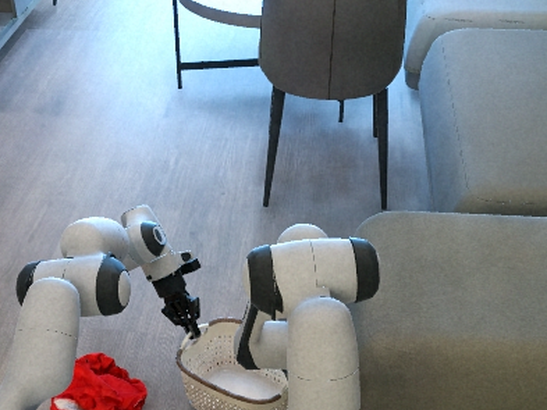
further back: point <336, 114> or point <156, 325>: point <336, 114>
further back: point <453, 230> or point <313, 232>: point <453, 230>
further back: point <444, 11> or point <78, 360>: point <444, 11>
